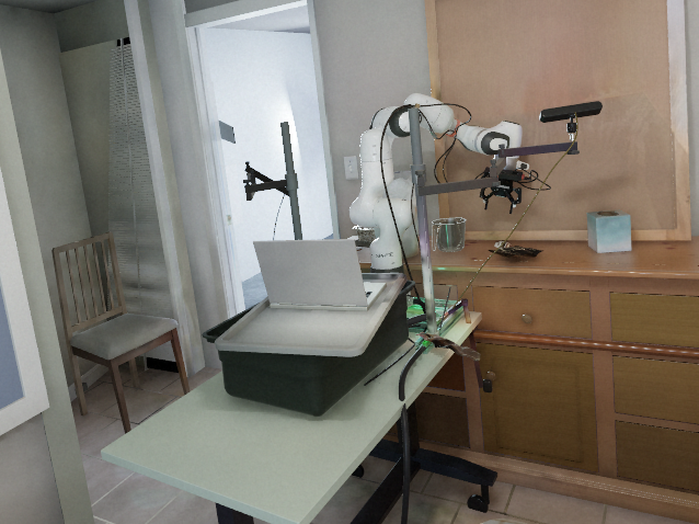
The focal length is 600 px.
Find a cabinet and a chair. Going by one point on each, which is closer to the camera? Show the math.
Cabinet: pixel (529, 315), depth ≈ 217.2 cm
Chair: pixel (117, 342), depth ≈ 306.5 cm
Compare the depths: 217.2 < 306.5
Closer: cabinet
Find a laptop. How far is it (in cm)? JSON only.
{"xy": [301, 273], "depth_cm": 170.9}
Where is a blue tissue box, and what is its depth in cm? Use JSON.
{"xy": [607, 225], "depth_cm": 215.7}
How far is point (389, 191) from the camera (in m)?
2.369
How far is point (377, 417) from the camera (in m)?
1.517
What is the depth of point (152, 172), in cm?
346.4
